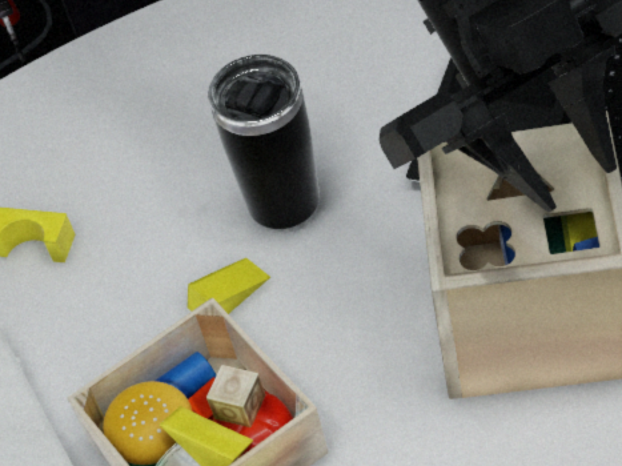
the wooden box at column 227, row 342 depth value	4.1 ft.
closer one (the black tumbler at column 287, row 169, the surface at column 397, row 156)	The surface at column 397, row 156.
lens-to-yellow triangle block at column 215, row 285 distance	4.2 ft.
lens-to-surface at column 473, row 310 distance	3.7 ft.
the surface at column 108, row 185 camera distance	4.6 ft.
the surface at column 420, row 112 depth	3.3 ft.
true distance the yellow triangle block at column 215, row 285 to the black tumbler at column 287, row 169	0.4 ft.
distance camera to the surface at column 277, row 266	4.3 ft.
